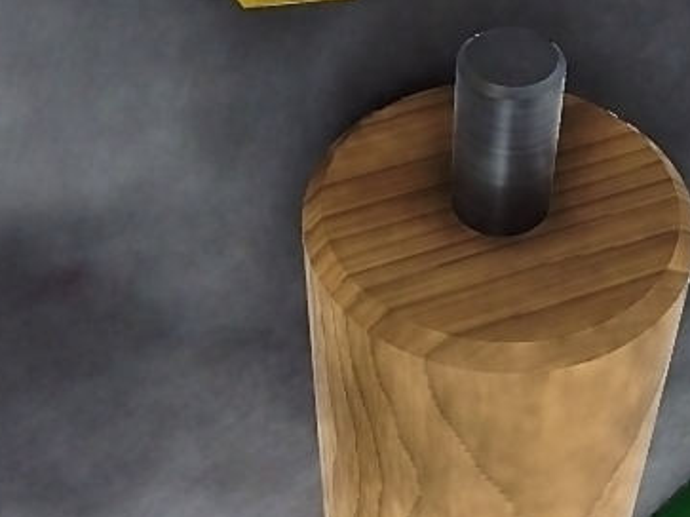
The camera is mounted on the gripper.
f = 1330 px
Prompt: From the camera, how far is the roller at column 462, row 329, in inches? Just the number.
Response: 4.8

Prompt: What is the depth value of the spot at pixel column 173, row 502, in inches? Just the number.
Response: 7.6

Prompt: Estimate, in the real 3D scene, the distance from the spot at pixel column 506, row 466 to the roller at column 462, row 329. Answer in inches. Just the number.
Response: 0.7

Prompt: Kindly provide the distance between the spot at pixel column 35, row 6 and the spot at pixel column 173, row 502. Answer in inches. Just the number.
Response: 3.7

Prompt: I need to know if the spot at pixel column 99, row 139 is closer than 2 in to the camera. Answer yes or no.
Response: no

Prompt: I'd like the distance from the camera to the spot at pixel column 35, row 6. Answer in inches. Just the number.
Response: 4.7

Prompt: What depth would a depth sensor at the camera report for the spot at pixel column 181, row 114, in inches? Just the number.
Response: 5.4

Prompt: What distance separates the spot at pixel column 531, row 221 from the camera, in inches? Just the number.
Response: 5.1

